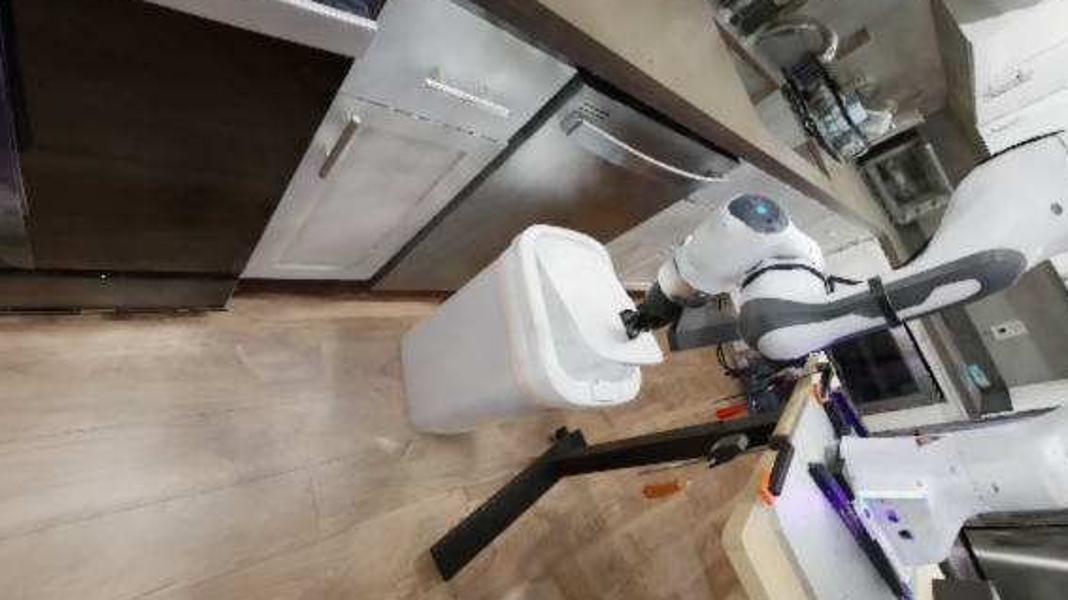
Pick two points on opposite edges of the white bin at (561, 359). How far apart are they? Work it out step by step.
True span ≈ 35.6 cm
Edge pixels: (511, 245), (540, 414)
Span in pixels = √((540 − 511)² + (414 − 245)²) = 171 px
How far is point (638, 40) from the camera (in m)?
0.69
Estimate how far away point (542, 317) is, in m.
0.82
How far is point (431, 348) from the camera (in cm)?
113.0
